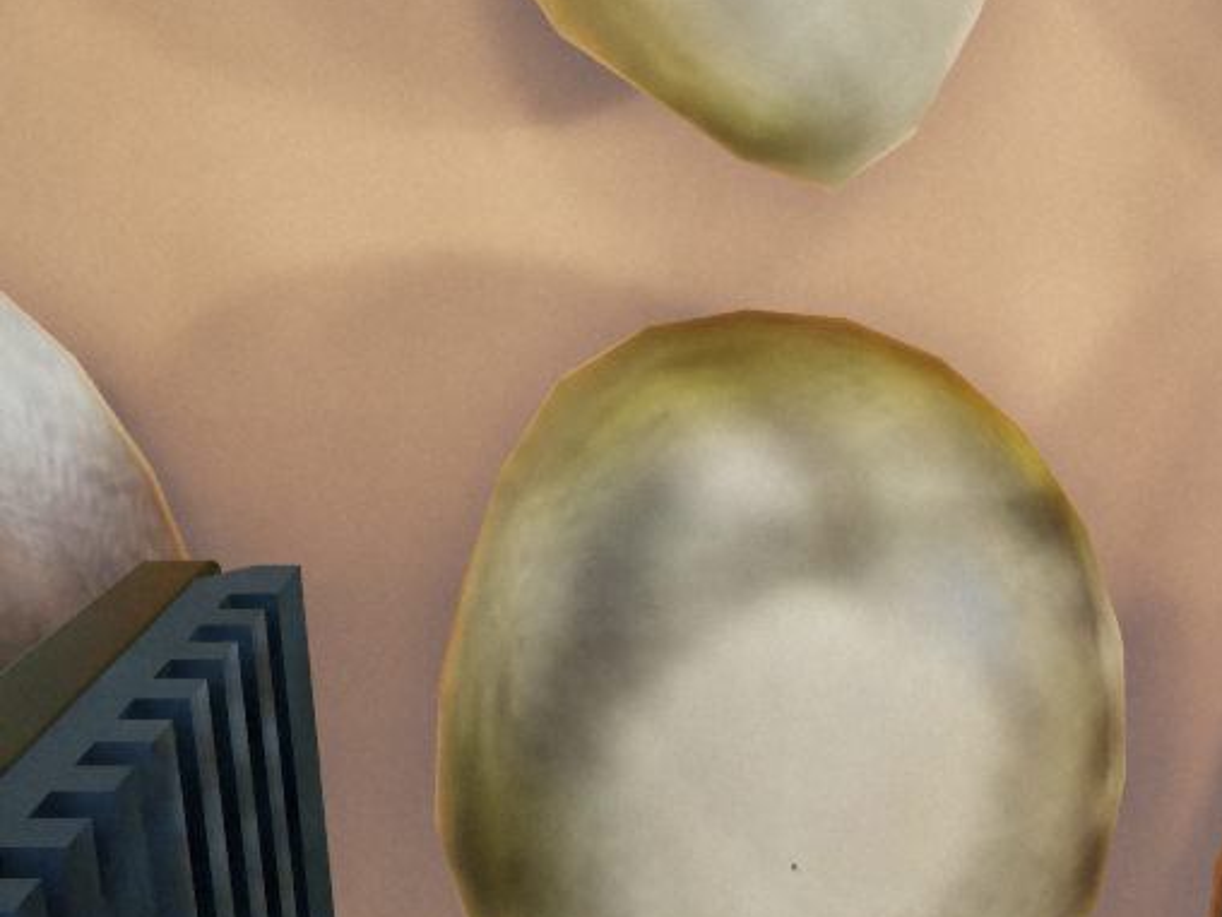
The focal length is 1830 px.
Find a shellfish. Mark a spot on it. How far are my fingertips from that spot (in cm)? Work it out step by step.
Where the fingertips would meet: pixel (769, 811), depth: about 8.5 cm
Shellfish: pixel (797, 711), depth: about 8.6 cm
Forward = object depth - fingertip depth = 8.6 - 8.5 = 0.1 cm
Right of the fingertips: about 0.1 cm
Down from the fingertips: about -0.5 cm
Total distance = sqrt(forward^2 + right^2 + down^2) = sqrt(0.1^2 + 0.1^2 + (-0.5)^2) = 0.5 cm
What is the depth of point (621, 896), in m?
0.088
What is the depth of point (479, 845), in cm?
9.0
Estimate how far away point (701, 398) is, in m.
0.084
